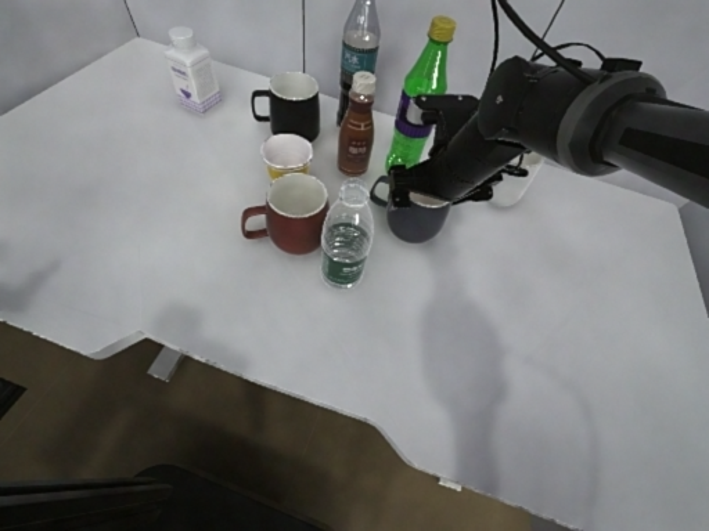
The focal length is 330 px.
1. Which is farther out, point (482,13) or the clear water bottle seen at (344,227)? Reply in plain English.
Point (482,13) is the farther one.
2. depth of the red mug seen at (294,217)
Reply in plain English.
It's 409 mm away.
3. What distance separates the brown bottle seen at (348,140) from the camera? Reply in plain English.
Maybe 514 mm.
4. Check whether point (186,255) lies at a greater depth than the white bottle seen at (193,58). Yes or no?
no
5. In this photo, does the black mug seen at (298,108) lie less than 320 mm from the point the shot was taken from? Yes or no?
no
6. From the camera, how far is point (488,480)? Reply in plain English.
Point (488,480) sits about 359 mm away.
